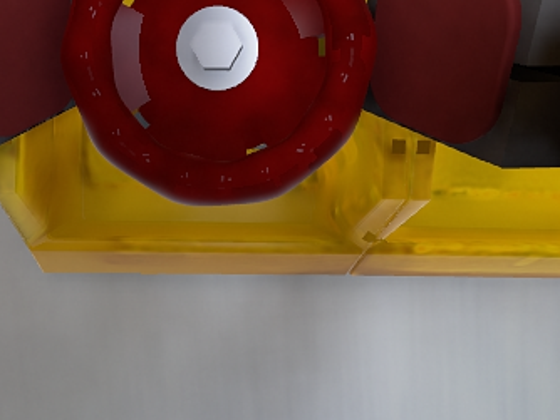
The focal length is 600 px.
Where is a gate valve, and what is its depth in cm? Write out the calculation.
Location: (307, 42)
Edges: (62, 66), (373, 66)
Size in the image = 373 - 62 = 311 px
Real size ≈ 6.0 cm
Distance from the camera = focal length * real size / size in the image = 600 * 6.0 / 311 = 11.6 cm
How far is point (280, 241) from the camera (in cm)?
22.1
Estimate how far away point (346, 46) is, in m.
0.114
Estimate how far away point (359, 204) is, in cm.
20.2
